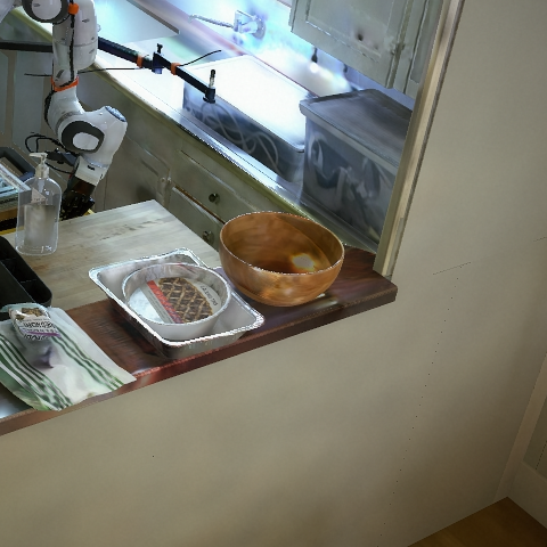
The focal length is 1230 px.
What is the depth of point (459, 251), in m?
3.002
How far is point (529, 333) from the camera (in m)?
3.443
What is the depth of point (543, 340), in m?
3.515
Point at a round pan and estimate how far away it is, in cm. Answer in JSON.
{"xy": [168, 302], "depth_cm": 259.7}
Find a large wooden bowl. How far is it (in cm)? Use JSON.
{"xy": [291, 268], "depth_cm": 278.9}
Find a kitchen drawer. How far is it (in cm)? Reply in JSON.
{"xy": [222, 198], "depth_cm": 373.3}
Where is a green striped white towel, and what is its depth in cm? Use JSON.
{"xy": [32, 378], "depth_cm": 234.1}
